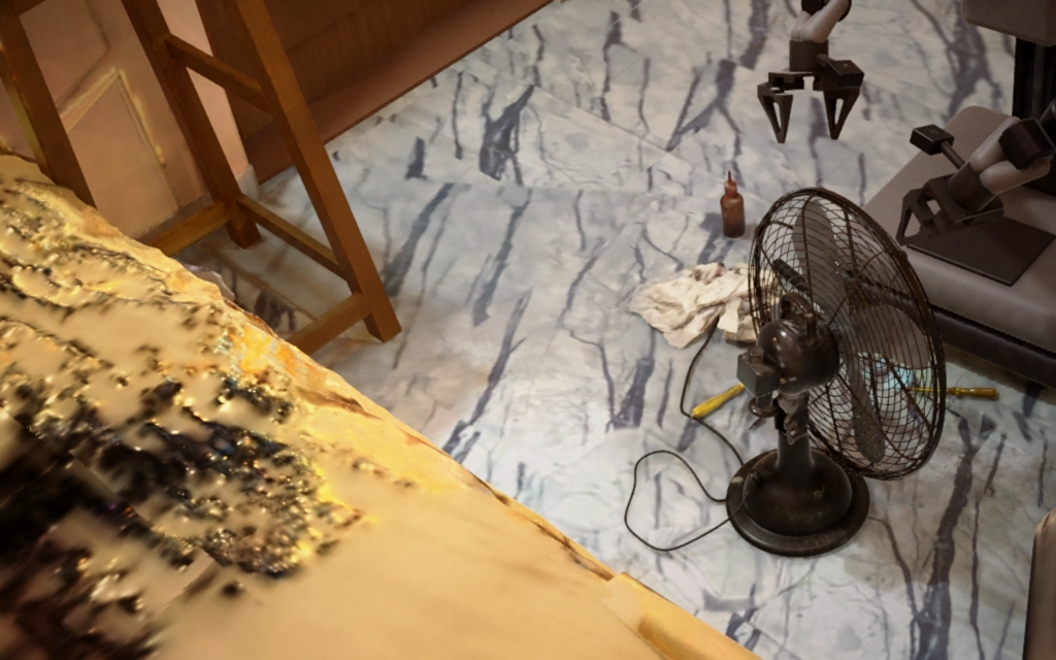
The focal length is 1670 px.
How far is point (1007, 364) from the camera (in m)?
2.786
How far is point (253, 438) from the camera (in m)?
2.067
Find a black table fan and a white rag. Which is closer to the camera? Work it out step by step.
Black table fan: pixel (782, 482), depth ~ 264.8 cm
White rag: pixel (691, 301), depth ~ 306.9 cm
Compare the depths: 264.8 < 306.9
Answer: black table fan
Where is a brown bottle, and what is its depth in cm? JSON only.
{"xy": [730, 220], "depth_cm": 319.3}
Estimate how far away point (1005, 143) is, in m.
2.105
